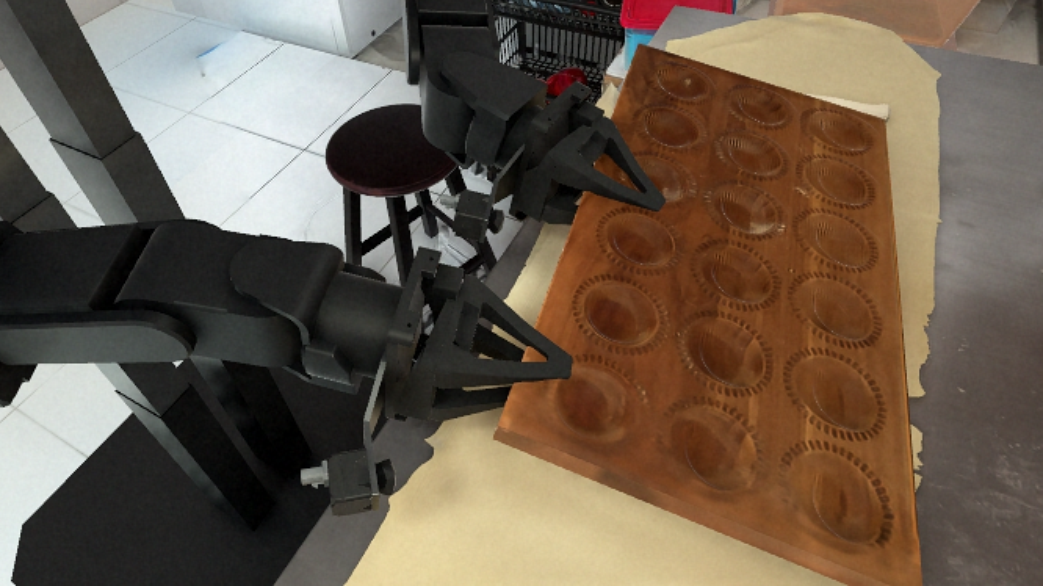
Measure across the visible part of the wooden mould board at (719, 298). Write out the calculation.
Real size ≈ 22.3 cm
Opposite edges: (565, 241), (906, 367)
Size in pixels = √((906 - 565)² + (367 - 241)²) = 364 px
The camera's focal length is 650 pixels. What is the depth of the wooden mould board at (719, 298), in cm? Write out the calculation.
Distance = focal length · real size / size in pixels = 650 · 22.3 / 364 = 39.8 cm
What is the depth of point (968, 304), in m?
0.468
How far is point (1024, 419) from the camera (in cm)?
40.6
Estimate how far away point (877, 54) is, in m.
0.695
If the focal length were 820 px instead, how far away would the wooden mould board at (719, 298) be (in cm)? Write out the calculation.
Distance = focal length · real size / size in pixels = 820 · 22.3 / 364 = 50.2 cm
